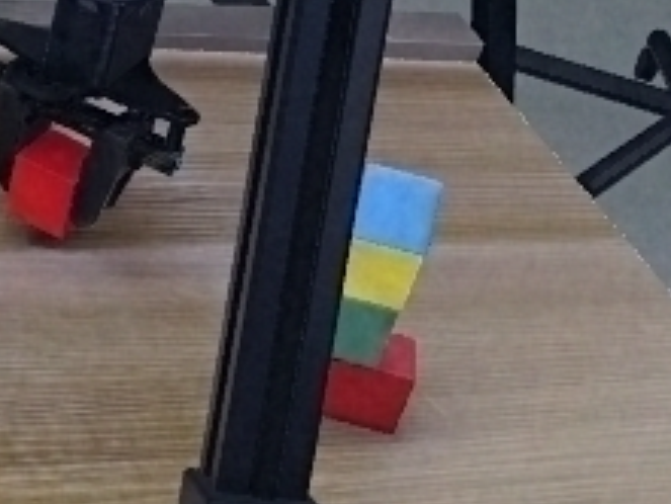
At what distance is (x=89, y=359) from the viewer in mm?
640

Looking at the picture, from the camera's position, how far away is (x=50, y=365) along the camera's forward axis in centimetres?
63.0

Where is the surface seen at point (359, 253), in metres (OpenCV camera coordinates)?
(0.009, 0.000, 0.608)

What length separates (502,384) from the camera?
70.8 centimetres

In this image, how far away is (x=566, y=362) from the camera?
735 mm

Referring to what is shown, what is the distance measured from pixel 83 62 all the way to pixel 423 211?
6.01 inches

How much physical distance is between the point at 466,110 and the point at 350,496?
0.335m

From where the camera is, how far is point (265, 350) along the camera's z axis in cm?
31.8

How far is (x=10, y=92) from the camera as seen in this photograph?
2.160 ft

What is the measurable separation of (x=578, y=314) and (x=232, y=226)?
0.169 meters

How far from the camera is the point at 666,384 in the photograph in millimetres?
745

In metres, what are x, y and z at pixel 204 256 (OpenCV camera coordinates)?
(-0.058, 0.002, 0.719)

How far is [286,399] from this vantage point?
319mm

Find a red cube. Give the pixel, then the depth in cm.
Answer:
(28,201), 67.8 cm
